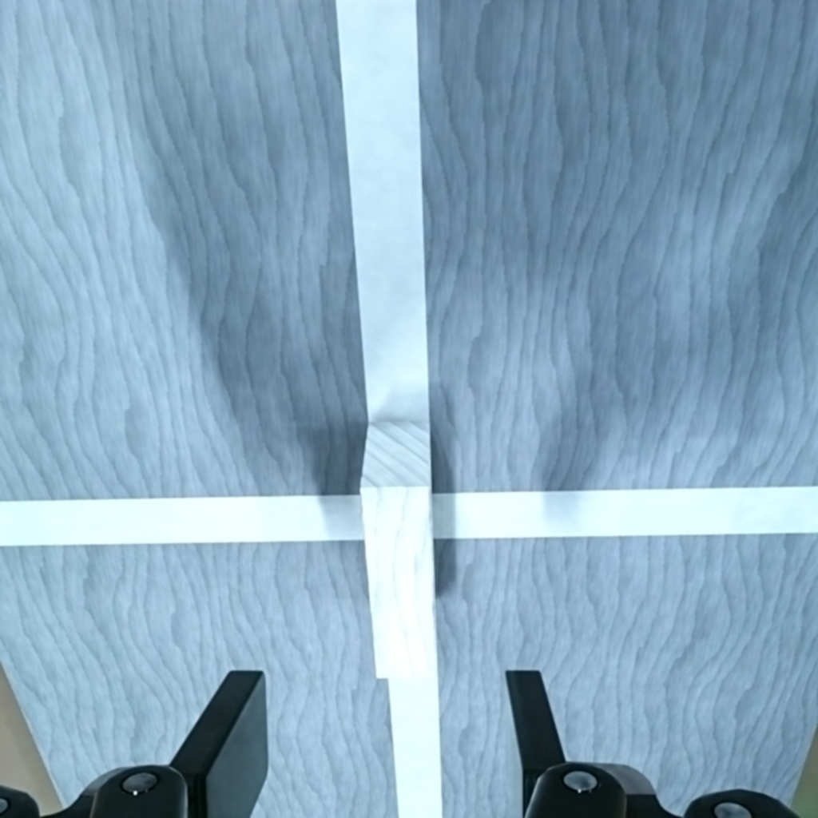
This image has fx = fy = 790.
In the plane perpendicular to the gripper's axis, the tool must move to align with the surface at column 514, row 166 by 25 mm to the right and 107 mm up.
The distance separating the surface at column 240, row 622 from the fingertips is 74 mm.
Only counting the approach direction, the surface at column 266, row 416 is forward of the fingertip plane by 32 mm.
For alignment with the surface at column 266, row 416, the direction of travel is left.
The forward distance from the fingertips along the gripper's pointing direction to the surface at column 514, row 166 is 8 mm.
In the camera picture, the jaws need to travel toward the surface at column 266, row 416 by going up.
